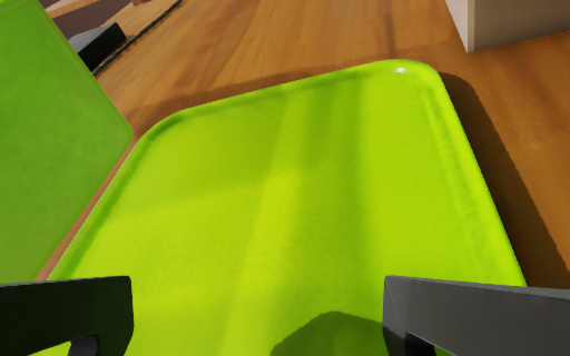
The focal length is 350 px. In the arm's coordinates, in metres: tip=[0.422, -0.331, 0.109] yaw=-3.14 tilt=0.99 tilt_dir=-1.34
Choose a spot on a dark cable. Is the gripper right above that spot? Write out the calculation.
Dark cable: at (153, 23)
Where the gripper would land: (283, 332)
Offset right in the image ≈ -0.174 m
Offset up in the image ≈ 0.399 m
Image right, in the arm's axes = (cos(yaw), sin(yaw)) = (cos(-3.14), sin(-3.14)) = (-1.000, -0.002)
Image up, in the arm's axes = (-sin(yaw), cos(yaw)) = (0.002, -1.000)
Move = offset right · image right + offset up · image up = -0.174 · (-1.000, -0.002) + 0.399 · (0.002, -1.000) = (0.175, -0.399) m
Target = tip + move = (0.422, -0.331) + (0.175, -0.399) = (0.597, -0.730) m
Distance to move = √(0.175² + (-0.399)²) = 0.436 m
Lined up (within 0.02 m)? 0.436 ≥ 0.02, so no
